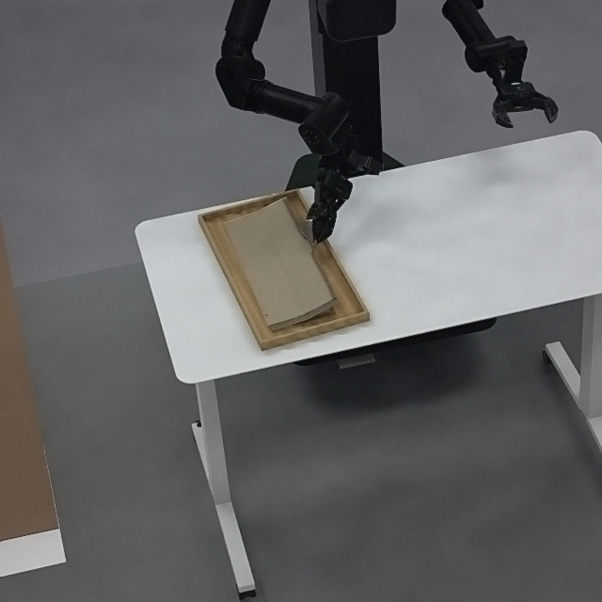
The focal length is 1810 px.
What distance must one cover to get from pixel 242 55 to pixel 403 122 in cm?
169.3

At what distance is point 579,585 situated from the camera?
452.7 cm

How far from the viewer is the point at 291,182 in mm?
5272

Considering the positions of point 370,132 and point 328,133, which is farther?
point 370,132

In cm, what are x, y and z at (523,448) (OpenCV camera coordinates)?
(60.0, 39.7, 488.3)

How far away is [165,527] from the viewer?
4.747 m

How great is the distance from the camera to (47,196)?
5.814m

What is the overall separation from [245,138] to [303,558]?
71.06 inches

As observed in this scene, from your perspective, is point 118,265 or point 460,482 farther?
point 118,265

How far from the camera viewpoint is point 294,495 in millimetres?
4804

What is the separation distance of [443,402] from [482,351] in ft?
0.759

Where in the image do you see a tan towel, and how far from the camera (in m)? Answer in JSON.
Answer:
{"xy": [267, 230], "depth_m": 4.348}

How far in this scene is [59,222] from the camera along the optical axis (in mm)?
5711

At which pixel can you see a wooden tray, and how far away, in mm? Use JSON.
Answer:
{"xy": [320, 329], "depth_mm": 4086}

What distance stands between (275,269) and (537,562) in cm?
104.7

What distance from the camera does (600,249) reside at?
4251 millimetres

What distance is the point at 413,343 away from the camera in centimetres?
500.4

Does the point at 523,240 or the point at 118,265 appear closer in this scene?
the point at 523,240

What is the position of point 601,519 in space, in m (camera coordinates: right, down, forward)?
(0.777, 0.566, 4.681)
